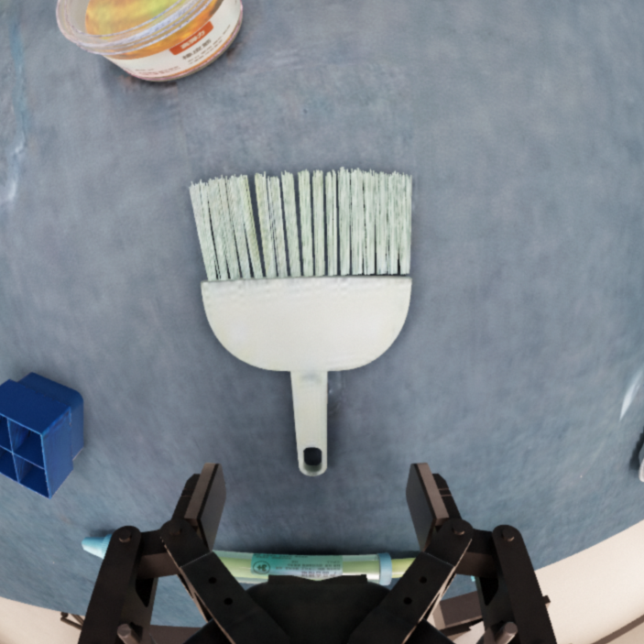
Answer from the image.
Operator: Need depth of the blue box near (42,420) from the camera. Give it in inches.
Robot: 7.2 inches
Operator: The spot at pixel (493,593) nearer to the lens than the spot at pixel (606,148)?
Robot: yes
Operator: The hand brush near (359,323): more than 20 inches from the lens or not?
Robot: no
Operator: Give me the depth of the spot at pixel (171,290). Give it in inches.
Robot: 8.4 inches
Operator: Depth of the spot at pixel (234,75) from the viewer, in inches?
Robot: 7.0 inches
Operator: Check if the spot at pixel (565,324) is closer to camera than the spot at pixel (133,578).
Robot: no
